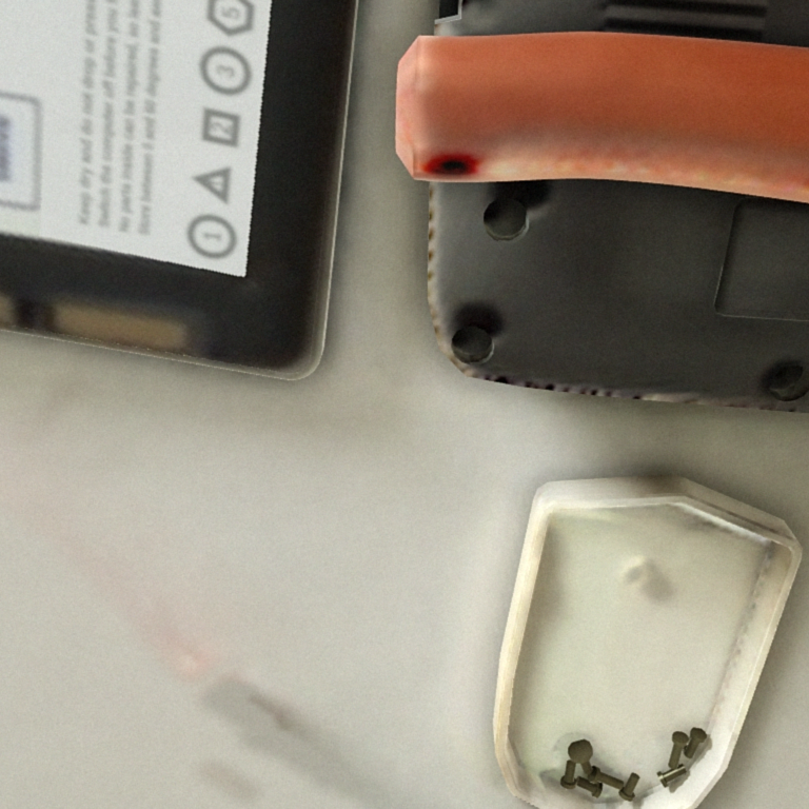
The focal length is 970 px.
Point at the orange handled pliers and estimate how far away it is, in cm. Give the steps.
Pixel: (672, 120)
Opposite edges: (687, 186), (704, 39)
Size in the image = √((704 - 687)² + (186 - 39)²) = 148 px
Physical size ≈ 1.3 cm
Distance = focal length × physical size / size in the image = 970 × 1.3 / 148 = 8.5 cm
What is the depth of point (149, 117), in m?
0.13
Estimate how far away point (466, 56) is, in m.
0.09
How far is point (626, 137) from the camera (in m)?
0.09
